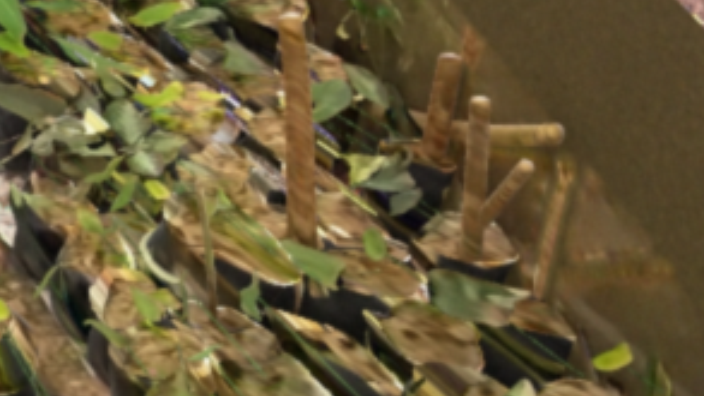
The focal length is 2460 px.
**How far away from the viewer does the spot at 8,116 sit? A rough figure will do.**
3.2 m

**What's the depth to the spot at 318,380? A rough figure will do.**
3.0 m

**What distance is the spot at 6,260 from the camera at? A rough figure will do.**
3.1 m

